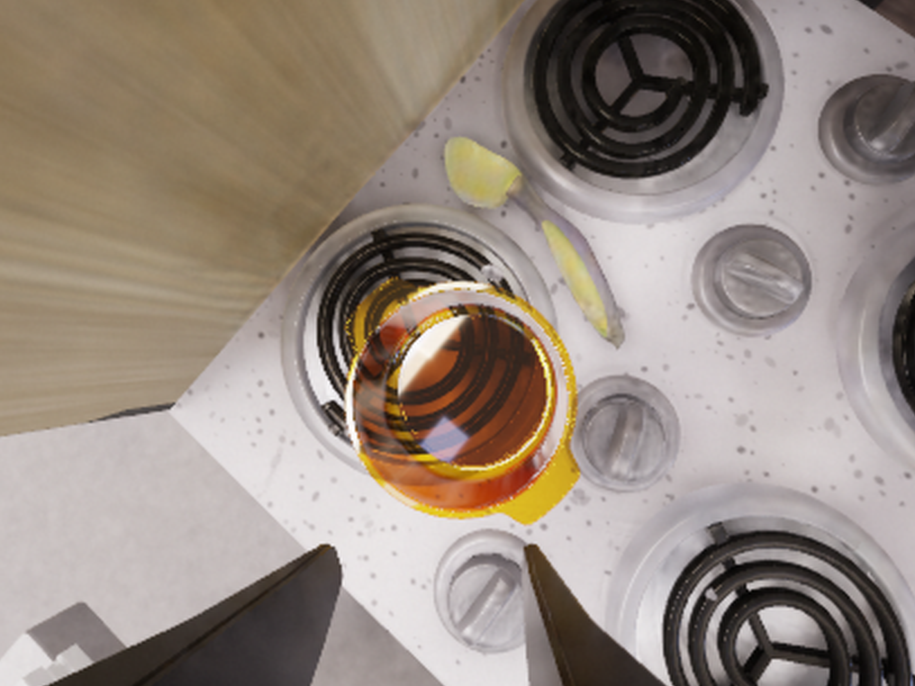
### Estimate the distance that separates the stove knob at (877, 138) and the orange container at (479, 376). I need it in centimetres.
About 20.7 cm.

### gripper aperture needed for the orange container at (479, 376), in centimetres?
About 8.6 cm.

